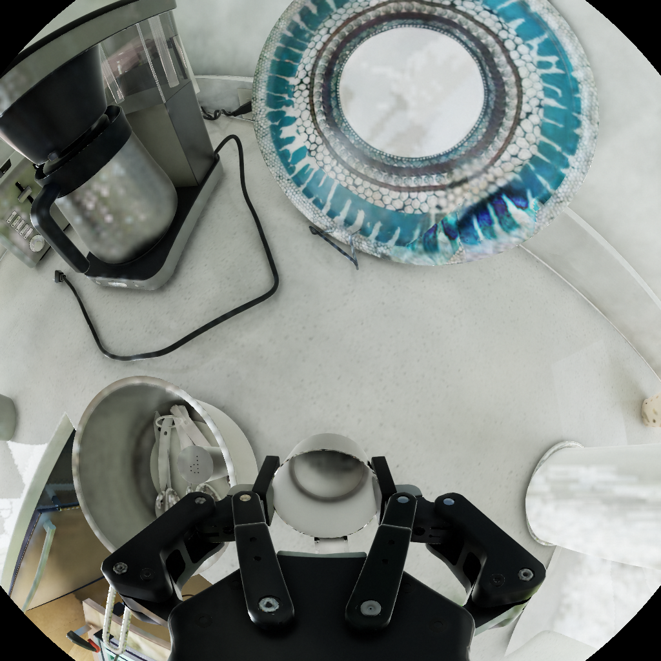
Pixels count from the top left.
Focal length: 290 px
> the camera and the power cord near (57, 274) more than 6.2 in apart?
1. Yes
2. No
1.
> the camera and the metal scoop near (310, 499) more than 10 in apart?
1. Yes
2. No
2.
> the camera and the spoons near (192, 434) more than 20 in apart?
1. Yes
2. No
2.
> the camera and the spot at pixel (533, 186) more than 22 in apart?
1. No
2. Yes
1.
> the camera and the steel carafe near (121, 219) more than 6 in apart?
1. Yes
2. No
1.
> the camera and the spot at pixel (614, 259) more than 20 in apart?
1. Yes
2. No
2.
